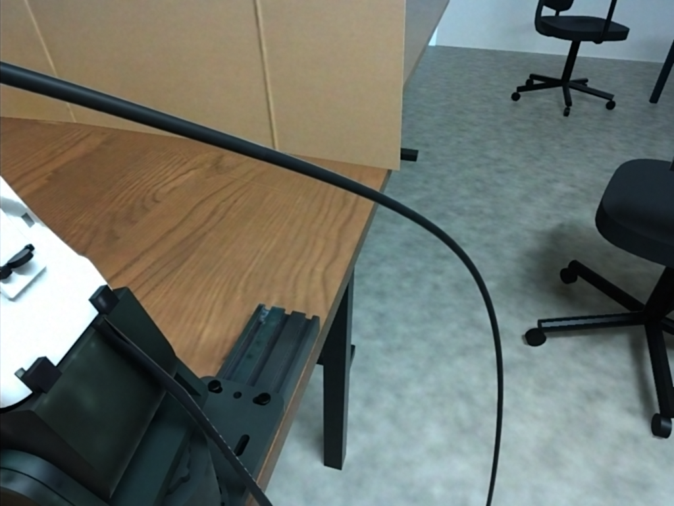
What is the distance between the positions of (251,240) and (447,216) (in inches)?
61.53

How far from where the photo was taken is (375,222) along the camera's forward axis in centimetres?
196.7

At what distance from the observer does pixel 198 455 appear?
0.798ft

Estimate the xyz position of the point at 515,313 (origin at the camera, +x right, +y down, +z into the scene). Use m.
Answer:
(0.576, 0.196, 1.539)

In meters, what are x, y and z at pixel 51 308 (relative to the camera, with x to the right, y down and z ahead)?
(-0.107, 0.021, 0.179)

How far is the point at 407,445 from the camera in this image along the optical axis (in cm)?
116.2

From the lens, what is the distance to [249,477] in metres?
0.265

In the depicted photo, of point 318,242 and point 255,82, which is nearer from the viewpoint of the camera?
point 318,242

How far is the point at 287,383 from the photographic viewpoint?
0.373 meters

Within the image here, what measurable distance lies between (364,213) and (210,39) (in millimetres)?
344

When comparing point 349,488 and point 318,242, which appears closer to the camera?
point 318,242

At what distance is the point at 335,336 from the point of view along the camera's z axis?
33.47 inches

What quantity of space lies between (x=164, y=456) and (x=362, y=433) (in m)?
1.029

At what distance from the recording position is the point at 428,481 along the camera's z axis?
1.090 metres

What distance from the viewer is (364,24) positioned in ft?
2.013

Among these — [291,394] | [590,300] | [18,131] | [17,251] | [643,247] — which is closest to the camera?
[17,251]

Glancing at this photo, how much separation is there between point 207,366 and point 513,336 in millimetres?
1245

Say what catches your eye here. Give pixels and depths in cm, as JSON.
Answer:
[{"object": "black cable", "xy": [289, 163], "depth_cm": 19.9}]
